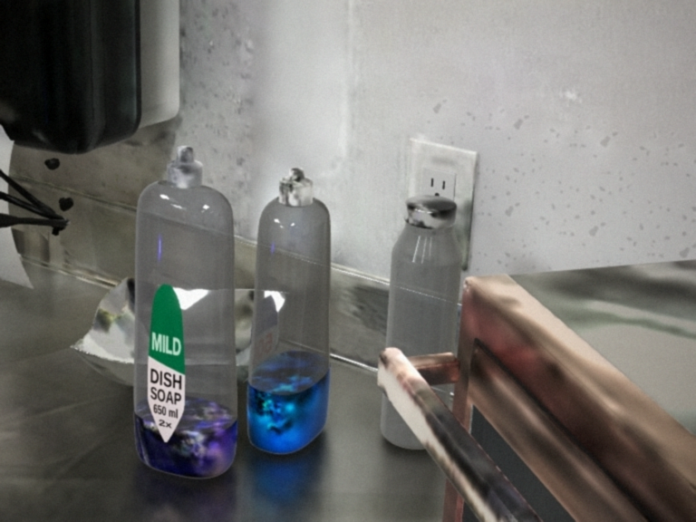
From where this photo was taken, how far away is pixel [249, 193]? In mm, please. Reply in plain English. About 1239 millimeters from the camera.
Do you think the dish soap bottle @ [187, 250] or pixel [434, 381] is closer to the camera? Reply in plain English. Pixel [434, 381] is closest.
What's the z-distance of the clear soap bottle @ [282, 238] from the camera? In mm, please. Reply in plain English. Roughly 985 millimeters.
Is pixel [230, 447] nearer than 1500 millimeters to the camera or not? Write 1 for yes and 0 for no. 1
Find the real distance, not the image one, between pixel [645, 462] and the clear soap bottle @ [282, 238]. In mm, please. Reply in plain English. I'd say 575 millimeters.
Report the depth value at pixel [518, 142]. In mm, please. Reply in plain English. It's 1058 millimeters away.
